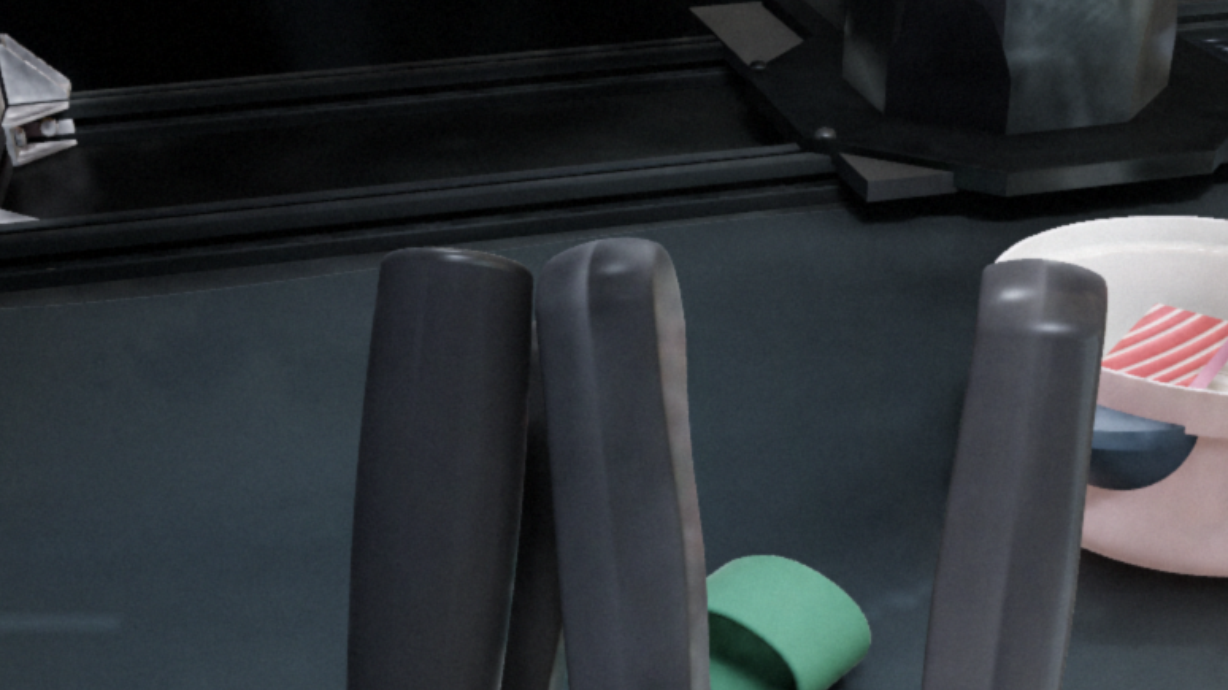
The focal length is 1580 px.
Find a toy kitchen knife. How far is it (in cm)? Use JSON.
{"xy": [616, 481], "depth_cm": 13.9}
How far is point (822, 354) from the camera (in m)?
0.52
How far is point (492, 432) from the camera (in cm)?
14.3
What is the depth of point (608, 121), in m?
0.73
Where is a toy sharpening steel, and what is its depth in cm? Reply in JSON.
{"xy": [406, 463], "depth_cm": 14.1}
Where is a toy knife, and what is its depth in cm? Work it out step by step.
Pixel: (1005, 614)
Edges: (934, 568), (1076, 587)
Apparent size = sqrt((1076 - 934)^2 + (587 - 568)^2) = 143 px
Actual size: about 1.2 cm
Distance from the camera = focal length * actual size / apparent size = 1580 * 1.2 / 143 = 13.3 cm
